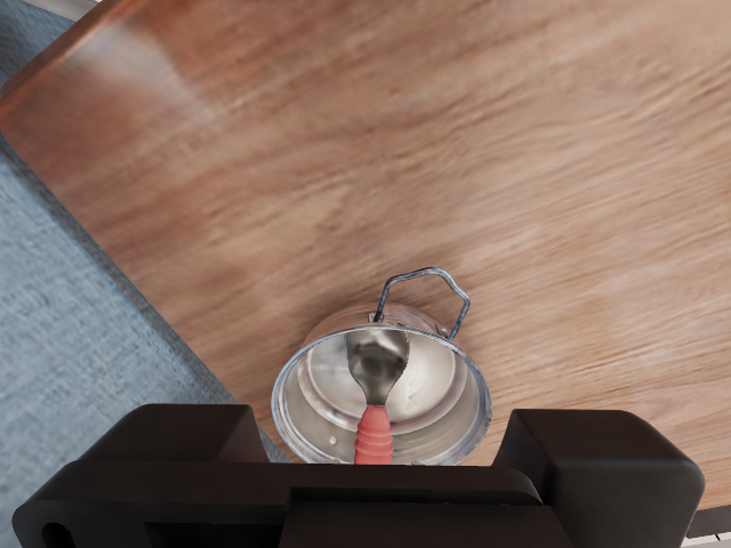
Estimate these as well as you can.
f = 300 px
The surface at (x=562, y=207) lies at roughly 12.5 centimeters from the camera.
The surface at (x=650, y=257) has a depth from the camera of 13.2 centimeters.
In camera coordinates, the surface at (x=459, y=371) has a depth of 16.1 centimeters.
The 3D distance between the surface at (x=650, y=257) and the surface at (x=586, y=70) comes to 8.5 centimeters.
